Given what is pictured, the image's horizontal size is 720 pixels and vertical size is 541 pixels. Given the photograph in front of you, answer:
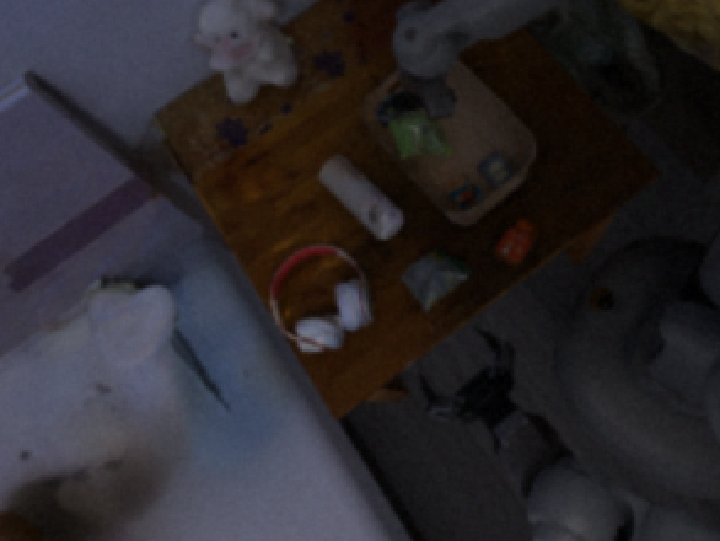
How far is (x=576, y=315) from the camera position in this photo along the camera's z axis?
1.575 m

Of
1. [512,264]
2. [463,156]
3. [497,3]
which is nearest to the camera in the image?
[497,3]

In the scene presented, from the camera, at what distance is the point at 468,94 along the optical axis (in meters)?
1.163

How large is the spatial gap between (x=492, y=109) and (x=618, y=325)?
706 mm

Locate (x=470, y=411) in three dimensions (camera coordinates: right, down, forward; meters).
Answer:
(0.153, 0.179, 0.857)

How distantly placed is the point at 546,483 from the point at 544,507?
0.082 ft

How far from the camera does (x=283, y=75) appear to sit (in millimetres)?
1248

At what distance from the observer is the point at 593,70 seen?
1.333 m

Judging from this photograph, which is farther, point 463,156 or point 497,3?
point 463,156

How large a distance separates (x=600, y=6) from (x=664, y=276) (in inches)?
26.50

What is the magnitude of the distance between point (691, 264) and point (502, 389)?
940mm

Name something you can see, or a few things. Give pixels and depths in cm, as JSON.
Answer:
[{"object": "white thermos bottle", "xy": [364, 202], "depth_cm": 115.2}, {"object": "beige storage basket", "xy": [482, 119], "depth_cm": 117.9}, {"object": "white plush lamb", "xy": [251, 35], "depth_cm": 117.0}]

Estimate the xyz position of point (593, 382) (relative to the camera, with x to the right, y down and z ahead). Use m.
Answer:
(0.567, 0.256, 1.525)

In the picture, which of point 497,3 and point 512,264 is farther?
point 512,264

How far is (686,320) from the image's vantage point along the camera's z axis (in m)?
0.877

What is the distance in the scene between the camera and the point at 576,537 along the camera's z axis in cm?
68.5

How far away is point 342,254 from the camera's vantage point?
3.847ft

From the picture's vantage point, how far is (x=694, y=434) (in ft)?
4.781
